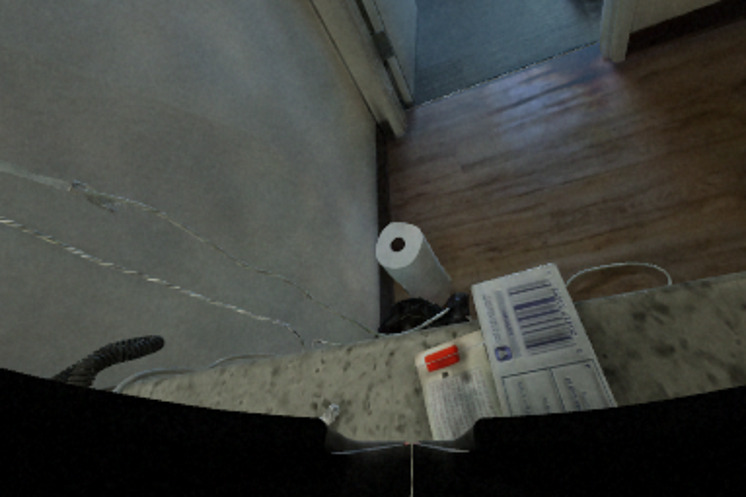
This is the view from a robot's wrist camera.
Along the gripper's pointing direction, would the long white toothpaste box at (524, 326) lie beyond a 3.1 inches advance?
No.
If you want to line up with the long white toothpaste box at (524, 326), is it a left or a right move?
right
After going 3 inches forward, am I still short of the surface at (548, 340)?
No.
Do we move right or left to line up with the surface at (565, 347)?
right
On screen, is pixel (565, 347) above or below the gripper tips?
Above.
